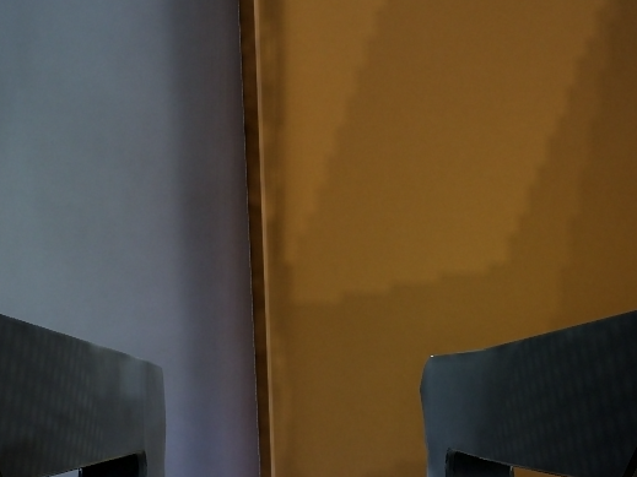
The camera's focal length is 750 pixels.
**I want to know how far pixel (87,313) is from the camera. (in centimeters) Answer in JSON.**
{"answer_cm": 13.8}

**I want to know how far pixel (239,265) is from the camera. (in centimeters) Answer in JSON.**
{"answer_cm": 14.5}

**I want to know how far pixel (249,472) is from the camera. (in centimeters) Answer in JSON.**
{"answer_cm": 16.8}

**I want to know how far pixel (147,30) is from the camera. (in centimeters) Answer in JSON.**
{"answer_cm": 12.1}

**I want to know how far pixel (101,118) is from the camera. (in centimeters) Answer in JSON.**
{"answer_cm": 12.4}

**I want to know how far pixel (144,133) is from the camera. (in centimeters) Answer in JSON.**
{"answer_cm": 12.7}

